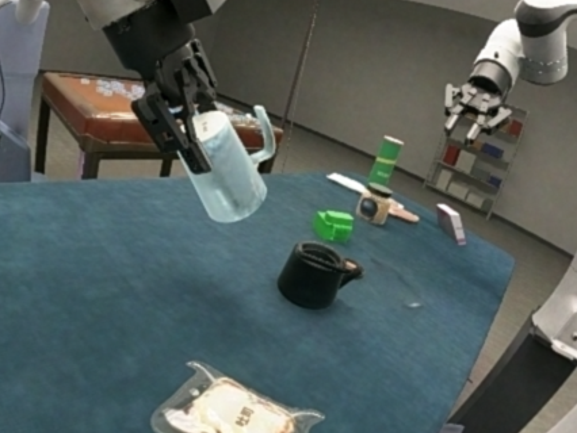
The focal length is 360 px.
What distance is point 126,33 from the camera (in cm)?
24.6

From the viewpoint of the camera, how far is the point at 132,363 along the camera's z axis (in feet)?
1.040

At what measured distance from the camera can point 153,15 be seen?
244 mm

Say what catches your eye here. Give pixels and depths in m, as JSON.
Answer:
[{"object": "light blue mug", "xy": [218, 190], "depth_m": 0.374}, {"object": "green can", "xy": [390, 153], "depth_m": 1.166}, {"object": "clear bag", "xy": [228, 417], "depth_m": 0.278}, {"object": "green toy block", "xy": [331, 221], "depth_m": 0.724}]

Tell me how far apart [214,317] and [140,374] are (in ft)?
0.430

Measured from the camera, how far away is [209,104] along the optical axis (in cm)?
37.3

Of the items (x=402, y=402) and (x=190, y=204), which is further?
(x=190, y=204)

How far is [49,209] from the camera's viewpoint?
0.498m

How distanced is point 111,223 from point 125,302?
0.189 metres

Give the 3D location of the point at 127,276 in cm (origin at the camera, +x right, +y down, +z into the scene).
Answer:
(-20.4, 8.1, 43.4)

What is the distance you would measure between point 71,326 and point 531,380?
0.829 m

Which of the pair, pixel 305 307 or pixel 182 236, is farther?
pixel 182 236

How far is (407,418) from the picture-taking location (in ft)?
1.170

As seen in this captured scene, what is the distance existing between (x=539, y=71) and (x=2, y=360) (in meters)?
0.896

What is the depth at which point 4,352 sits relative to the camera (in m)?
0.254

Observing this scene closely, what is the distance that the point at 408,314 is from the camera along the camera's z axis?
1.851ft

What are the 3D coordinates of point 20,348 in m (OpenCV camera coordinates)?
(-0.250, 0.135, 0.268)

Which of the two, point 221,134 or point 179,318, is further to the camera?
point 179,318
